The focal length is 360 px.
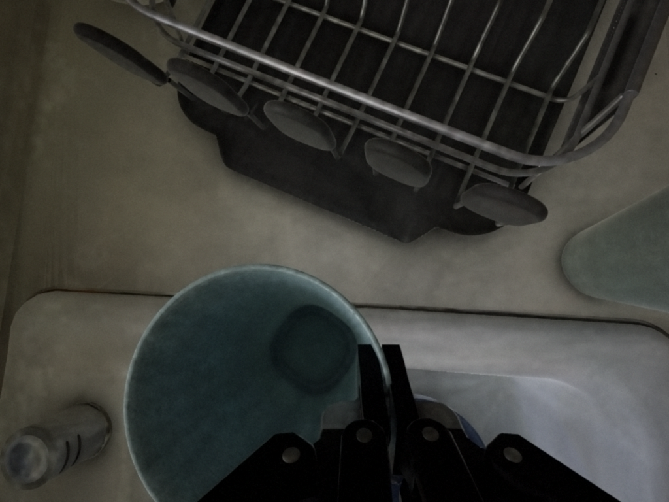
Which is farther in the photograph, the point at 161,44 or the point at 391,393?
the point at 161,44

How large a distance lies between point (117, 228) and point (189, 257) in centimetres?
7.3

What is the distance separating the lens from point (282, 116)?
18.7cm

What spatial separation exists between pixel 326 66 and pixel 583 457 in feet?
1.344

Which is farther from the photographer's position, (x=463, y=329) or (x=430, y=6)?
(x=430, y=6)

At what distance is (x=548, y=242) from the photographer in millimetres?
302

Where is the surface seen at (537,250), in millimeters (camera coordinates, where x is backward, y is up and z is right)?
(-302, 0, 168)

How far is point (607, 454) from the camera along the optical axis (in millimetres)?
296

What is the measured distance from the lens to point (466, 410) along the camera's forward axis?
0.466 m

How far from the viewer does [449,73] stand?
0.303m

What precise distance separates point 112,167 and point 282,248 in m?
0.178

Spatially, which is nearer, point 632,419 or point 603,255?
point 603,255

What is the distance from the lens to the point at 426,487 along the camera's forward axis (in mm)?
80

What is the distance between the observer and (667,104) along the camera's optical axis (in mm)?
309

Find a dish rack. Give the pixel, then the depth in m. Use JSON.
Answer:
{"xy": [614, 79], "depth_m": 0.225}

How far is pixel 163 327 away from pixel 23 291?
0.977 ft

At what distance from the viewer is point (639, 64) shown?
0.193 metres

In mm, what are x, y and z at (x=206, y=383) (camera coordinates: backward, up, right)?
(-167, -61, -58)
